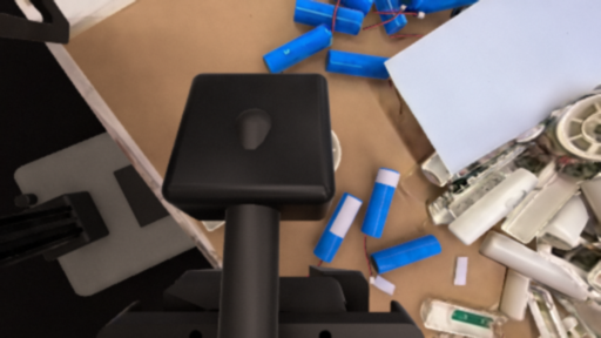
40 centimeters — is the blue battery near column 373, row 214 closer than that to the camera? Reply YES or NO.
YES.
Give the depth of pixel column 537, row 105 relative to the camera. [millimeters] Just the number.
216
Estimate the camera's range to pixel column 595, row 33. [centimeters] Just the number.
20.6
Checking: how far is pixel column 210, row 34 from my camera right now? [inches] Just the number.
9.6
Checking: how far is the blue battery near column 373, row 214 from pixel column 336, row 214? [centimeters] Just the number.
4.0
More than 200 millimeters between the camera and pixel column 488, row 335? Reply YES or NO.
YES.
